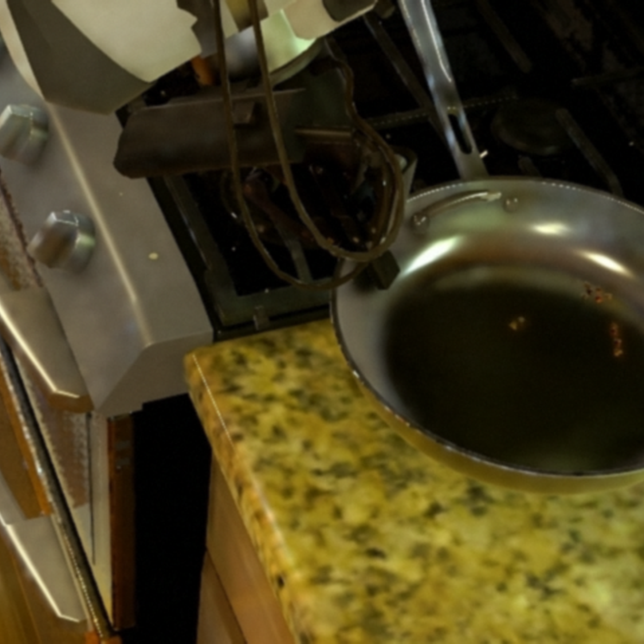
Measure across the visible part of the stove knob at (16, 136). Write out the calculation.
True span ≈ 4.5 cm
Opposite edges: (8, 159), (28, 105)
Span in pixels = √((28 − 8)² + (159 − 105)²) = 58 px
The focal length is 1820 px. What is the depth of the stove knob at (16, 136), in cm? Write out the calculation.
Distance from the camera = focal length × true span / span in pixels = 1820 × 4.5 / 58 = 141.2 cm
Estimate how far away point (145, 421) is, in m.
1.329
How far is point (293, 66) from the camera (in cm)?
108.6
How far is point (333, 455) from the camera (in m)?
1.235
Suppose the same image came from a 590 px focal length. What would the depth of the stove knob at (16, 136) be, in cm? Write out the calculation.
Distance from the camera = focal length × true span / span in pixels = 590 × 4.5 / 58 = 45.8 cm
